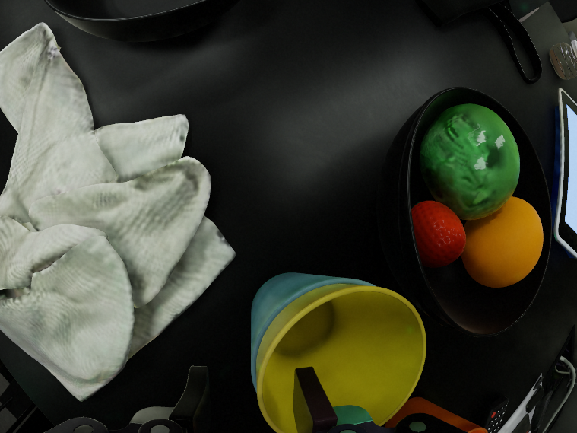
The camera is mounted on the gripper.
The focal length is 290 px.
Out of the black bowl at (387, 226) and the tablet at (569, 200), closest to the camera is the black bowl.
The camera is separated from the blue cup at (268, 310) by 5.1 inches.
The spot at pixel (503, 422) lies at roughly 12.0 inches from the camera.
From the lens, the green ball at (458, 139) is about 6.2 inches away.
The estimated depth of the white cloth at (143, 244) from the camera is 6.0 inches.
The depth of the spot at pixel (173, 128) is 7.1 inches.
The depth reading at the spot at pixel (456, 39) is 10.3 inches.
